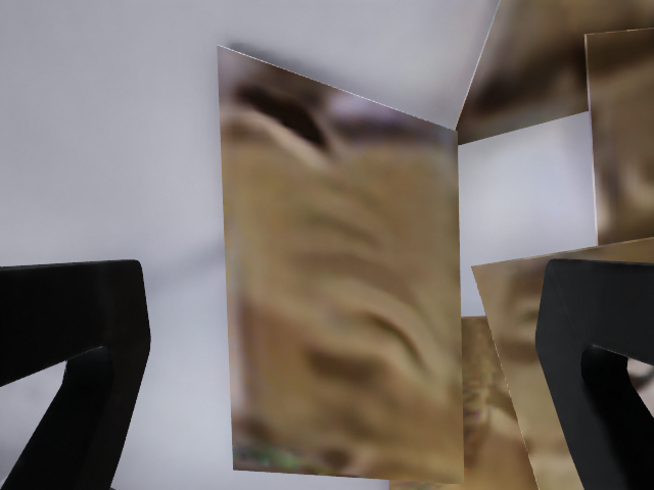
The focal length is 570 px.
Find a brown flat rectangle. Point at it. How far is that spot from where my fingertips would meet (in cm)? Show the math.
Where the fingertips would meet: at (343, 302), depth ≈ 8.4 cm
Brown flat rectangle: at (298, 254), depth ≈ 10.0 cm
Ahead = object depth - fingertip depth = 10.0 - 8.4 = 1.6 cm
Right of the fingertips ≈ -0.7 cm
Down from the fingertips ≈ -0.7 cm
Straight-line distance = √(ahead² + right² + down²) = √(1.6² + (-0.7)² + (-0.7)²) = 1.9 cm
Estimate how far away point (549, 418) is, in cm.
11.0
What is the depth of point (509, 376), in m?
0.11
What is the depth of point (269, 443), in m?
0.12
